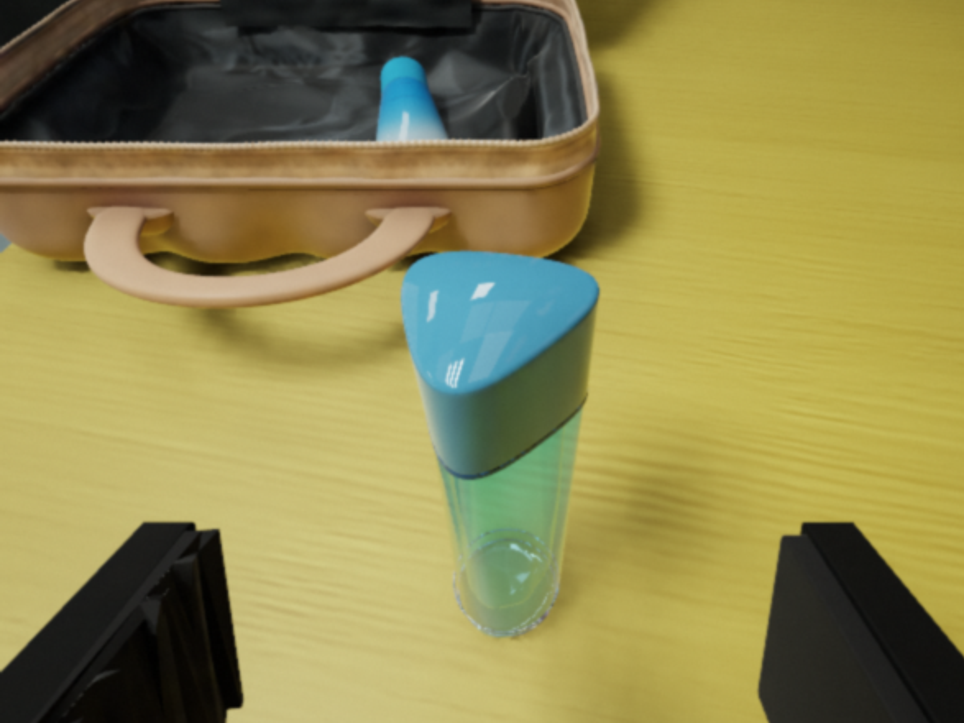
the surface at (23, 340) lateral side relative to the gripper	left
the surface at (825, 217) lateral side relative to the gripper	right
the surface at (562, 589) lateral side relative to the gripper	right
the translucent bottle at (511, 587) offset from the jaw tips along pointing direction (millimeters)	80
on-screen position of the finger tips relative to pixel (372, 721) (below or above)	above
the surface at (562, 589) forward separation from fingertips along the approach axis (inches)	4
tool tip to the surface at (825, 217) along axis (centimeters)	30
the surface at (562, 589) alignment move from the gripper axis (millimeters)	16 right, then 93 down
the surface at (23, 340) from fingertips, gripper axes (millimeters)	230 left, then 41 down, then 217 forward
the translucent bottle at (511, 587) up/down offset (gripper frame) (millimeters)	64 down
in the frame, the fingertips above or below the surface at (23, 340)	below
